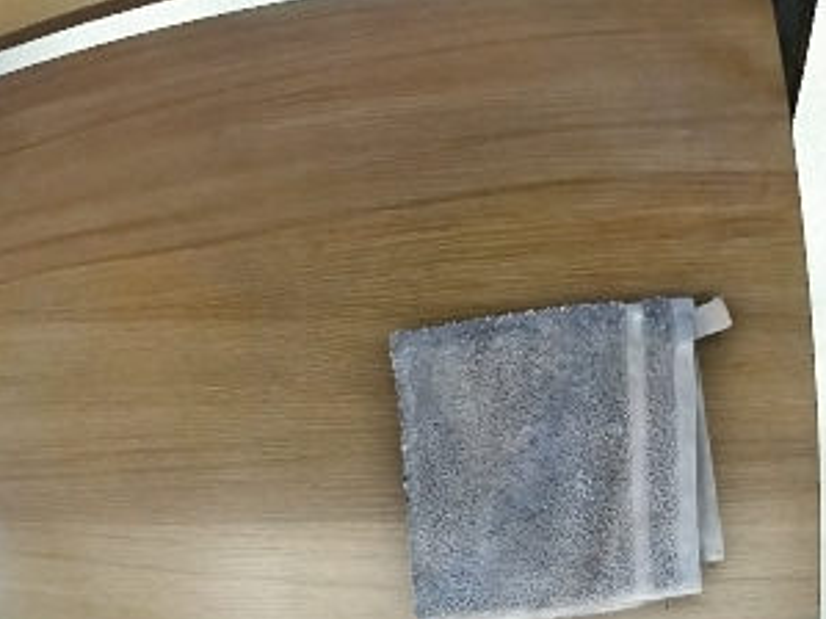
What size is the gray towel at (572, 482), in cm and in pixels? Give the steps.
True size ≈ 17.5 cm
Edges: (558, 307), (584, 616)
Size in the image = √((584 − 558)² + (616 − 307)²) = 310 px
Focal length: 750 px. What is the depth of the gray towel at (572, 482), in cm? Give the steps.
Depth = focal length × true size ÷ size in the image = 750 × 17.5 ÷ 310 = 42.3 cm
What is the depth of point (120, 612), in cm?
44.9
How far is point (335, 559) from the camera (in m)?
0.442
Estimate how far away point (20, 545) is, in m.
0.452
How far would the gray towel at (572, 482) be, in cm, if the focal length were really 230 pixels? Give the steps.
Depth = focal length × true size ÷ size in the image = 230 × 17.5 ÷ 310 = 13.0 cm
